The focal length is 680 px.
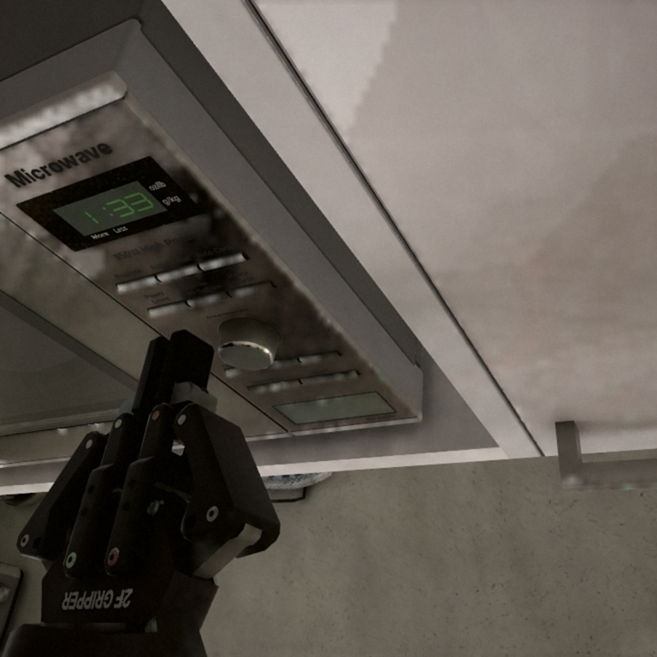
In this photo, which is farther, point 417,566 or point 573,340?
point 417,566

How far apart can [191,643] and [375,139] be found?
0.577 ft

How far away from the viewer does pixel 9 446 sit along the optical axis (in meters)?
0.514

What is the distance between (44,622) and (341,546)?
2.456 ft

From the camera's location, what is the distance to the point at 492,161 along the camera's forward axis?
0.199 meters

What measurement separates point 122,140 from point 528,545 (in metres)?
0.777

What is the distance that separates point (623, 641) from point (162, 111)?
77.3 centimetres

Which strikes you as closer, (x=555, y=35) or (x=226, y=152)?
(x=555, y=35)

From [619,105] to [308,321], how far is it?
0.560ft

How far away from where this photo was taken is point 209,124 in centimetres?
25.1

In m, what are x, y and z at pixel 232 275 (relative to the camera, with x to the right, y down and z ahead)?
(-0.041, -0.022, 0.289)

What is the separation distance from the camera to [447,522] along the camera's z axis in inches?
36.07

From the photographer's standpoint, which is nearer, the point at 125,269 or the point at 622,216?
the point at 622,216

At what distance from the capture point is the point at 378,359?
14.04 inches

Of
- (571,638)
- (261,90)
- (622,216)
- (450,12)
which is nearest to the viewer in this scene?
(450,12)

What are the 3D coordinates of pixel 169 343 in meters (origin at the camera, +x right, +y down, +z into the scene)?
(-0.070, 0.007, 0.301)

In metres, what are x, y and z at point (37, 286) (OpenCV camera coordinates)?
(-0.133, -0.019, 0.313)

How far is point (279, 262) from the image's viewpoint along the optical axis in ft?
0.920

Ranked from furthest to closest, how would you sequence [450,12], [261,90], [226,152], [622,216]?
[226,152]
[622,216]
[261,90]
[450,12]

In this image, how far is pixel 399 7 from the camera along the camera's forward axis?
16.0 cm

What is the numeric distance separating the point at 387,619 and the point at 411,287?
74.5cm

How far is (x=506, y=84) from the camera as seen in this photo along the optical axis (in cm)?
17.5

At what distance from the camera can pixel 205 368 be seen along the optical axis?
1.005 feet
